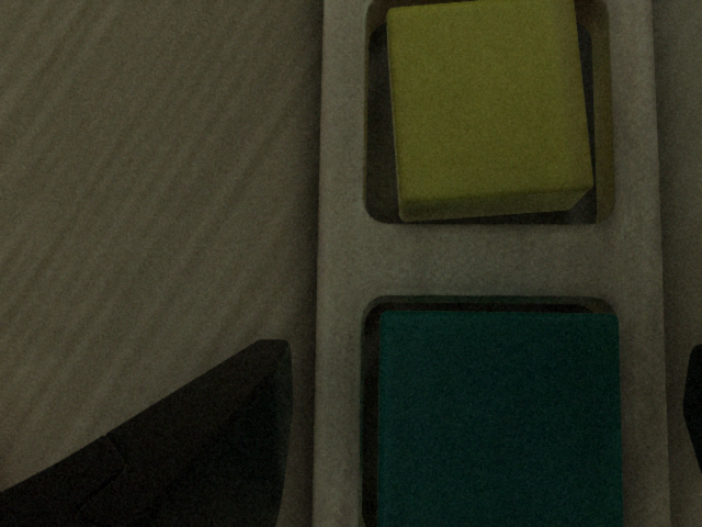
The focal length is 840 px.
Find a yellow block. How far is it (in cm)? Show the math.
Location: (493, 126)
Edges: (391, 114), (584, 100)
Span in the image = √((584 - 391)² + (114 - 100)²) = 194 px
Real span ≈ 3.0 cm
Depth = focal length · real span / span in the image = 840 · 3.0 / 194 = 13.0 cm
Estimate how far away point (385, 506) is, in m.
0.115
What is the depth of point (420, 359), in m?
0.118
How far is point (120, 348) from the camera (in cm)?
14.8
